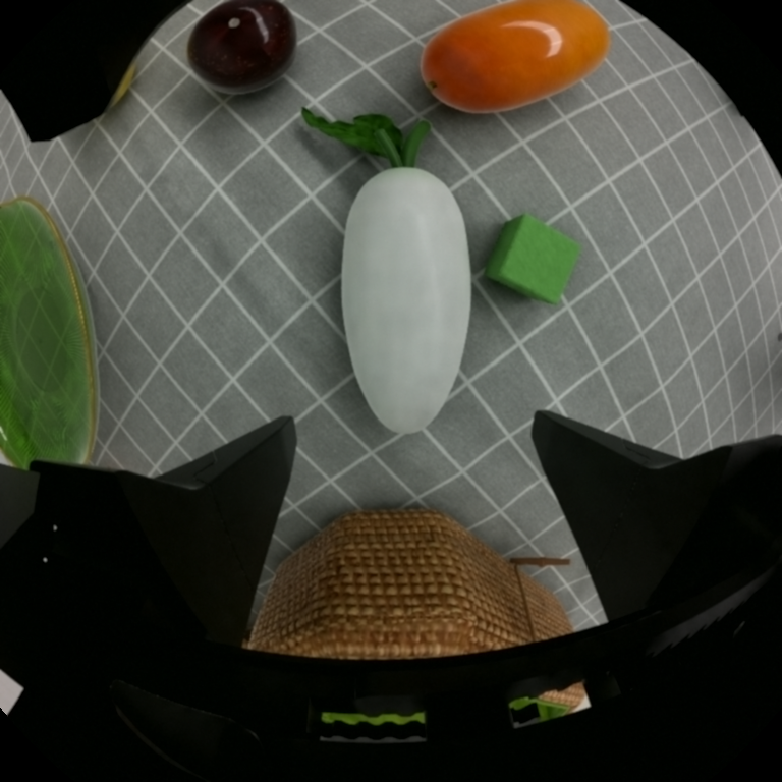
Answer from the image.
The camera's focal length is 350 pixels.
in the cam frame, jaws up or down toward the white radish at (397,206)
Up
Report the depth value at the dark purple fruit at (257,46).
9.9 centimetres
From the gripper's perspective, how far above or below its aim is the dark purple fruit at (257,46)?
Up 17.1 centimetres
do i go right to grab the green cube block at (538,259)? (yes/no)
Yes
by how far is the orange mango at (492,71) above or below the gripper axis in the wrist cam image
Up 14.5 centimetres
